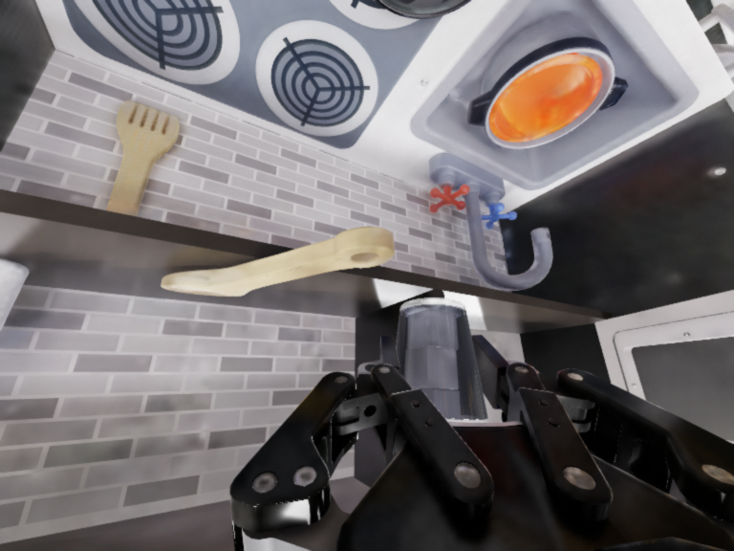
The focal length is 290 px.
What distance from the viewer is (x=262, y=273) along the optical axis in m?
0.148

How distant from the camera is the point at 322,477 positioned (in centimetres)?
7.0

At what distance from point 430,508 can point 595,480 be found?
3.8cm

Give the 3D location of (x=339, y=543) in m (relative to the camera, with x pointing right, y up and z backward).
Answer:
(-0.006, -0.058, -0.062)

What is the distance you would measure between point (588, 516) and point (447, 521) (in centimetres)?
3.0

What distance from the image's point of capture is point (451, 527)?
0.060 meters

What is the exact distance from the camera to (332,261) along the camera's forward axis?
0.433 ft

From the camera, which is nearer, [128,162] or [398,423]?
[398,423]

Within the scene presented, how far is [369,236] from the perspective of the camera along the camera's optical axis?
11.9 centimetres

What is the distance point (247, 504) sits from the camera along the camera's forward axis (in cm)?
6.5

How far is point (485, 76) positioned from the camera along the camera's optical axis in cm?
33.7

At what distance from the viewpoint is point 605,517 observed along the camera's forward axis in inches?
2.40

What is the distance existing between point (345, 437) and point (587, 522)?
7.7 centimetres

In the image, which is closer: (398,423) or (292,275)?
(398,423)

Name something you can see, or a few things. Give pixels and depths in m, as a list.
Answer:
- red tap handle (450,200): 0.362 m
- faucet (489,275): 0.346 m
- wooden utensil (153,132): 0.261 m
- wooden spoon (354,252): 0.121 m

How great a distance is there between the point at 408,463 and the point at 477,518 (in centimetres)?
2.1

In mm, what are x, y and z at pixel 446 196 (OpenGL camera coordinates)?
(101, 100, -362)

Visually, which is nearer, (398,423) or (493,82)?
(398,423)
